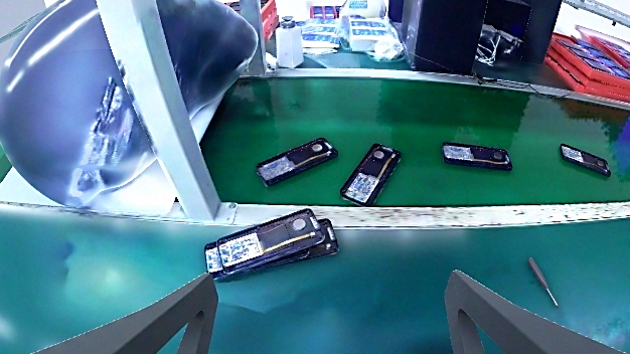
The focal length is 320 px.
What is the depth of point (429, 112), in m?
0.646
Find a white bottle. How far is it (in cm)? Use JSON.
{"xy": [292, 58], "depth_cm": 75.1}
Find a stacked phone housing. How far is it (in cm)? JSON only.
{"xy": [231, 255], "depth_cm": 37.6}
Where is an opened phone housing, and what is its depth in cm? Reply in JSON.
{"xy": [371, 166], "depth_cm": 52.0}
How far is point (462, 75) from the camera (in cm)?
75.3
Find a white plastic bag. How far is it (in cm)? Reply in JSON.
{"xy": [360, 12], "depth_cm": 94.5}
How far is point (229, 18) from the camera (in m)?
0.483
